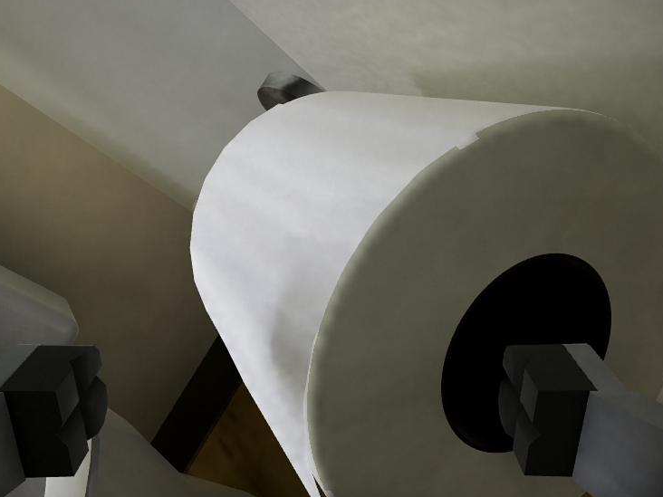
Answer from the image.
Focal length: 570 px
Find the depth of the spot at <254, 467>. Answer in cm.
Looks like 100.7 cm.
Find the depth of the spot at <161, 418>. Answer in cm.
Looks like 113.6 cm.
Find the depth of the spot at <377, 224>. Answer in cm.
Looks like 9.8 cm.
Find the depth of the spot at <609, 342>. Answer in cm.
Looks like 13.3 cm.
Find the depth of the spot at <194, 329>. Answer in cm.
Looks like 114.5 cm.
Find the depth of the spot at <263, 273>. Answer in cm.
Looks like 12.5 cm.
